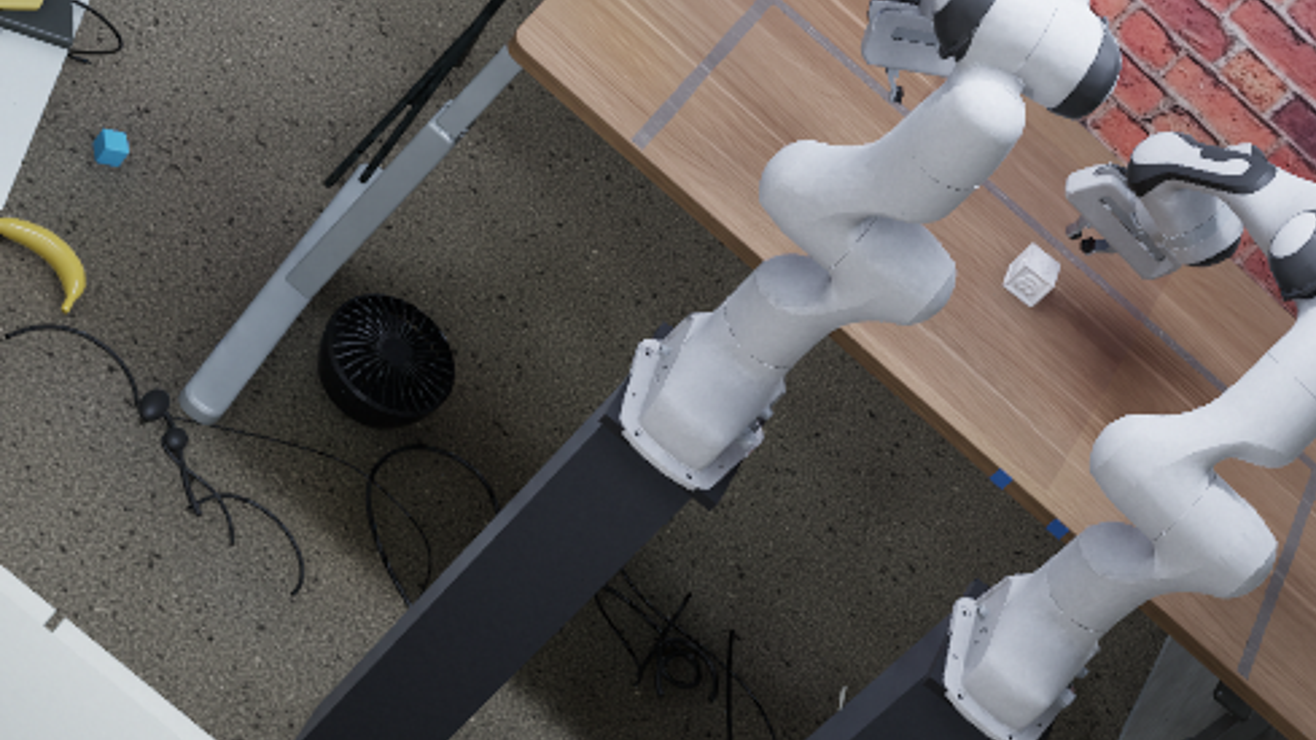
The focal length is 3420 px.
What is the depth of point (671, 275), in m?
5.690
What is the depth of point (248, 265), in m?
5.121
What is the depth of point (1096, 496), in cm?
449.5
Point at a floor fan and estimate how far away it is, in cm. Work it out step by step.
Location: (380, 367)
Endpoints: (334, 312), (433, 411)
Size in the image = √((433 − 334)² + (411 − 312)²) = 140 px
Actual size ≈ 20.5 cm
Depth = focal length × actual size ÷ size in the image = 3420 × 20.5 ÷ 140 = 500.8 cm
